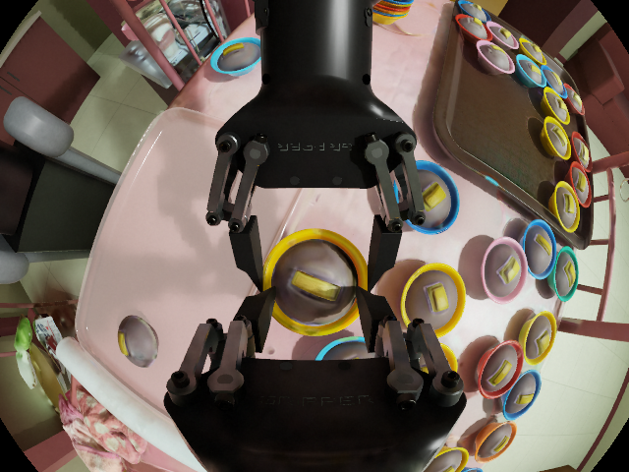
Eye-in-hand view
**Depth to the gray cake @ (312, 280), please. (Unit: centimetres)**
15.4 cm

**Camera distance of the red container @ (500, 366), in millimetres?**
203 mm

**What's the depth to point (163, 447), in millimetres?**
179 mm

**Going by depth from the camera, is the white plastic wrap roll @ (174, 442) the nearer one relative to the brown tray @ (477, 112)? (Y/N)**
Y

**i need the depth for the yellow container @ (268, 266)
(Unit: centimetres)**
17.4 cm

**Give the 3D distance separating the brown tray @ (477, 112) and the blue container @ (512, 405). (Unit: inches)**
15.8 in

